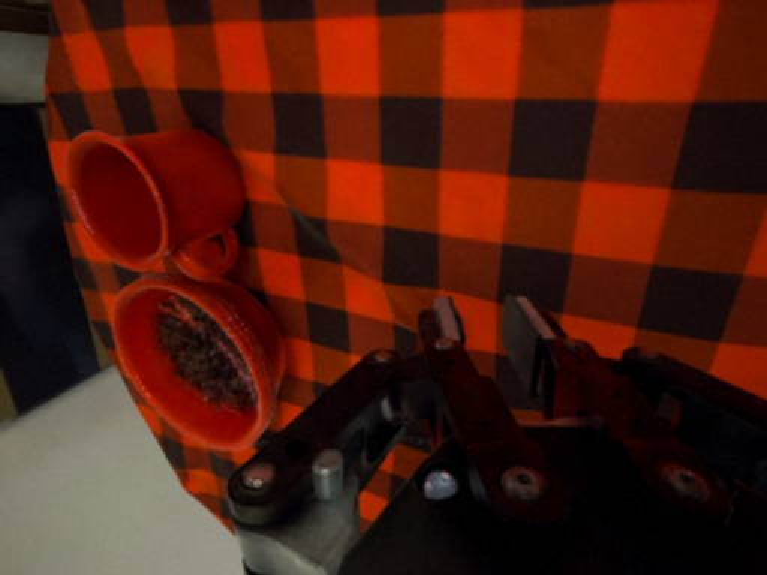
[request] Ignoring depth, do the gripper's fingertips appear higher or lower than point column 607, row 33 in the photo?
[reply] lower
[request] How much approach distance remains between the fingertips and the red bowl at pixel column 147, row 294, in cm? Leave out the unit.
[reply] 17.0
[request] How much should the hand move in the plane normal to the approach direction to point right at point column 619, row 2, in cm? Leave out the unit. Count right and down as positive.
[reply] [6.9, -12.4]
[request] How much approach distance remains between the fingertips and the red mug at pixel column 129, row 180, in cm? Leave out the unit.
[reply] 17.4
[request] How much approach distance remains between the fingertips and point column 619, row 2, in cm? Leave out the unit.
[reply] 7.8
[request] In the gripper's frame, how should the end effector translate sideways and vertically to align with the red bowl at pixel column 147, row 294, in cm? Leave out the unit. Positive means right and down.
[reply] [-23.8, 6.1]
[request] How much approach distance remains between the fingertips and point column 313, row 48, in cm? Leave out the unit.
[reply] 14.5
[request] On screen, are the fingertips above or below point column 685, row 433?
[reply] above
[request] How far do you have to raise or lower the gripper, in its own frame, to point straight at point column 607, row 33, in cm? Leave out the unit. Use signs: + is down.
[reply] -11.2
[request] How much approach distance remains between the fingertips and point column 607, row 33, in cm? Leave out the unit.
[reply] 8.0
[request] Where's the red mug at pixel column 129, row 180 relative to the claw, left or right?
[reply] left
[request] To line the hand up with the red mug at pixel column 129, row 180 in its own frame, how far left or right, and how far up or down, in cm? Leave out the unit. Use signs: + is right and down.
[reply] [-23.5, -3.1]
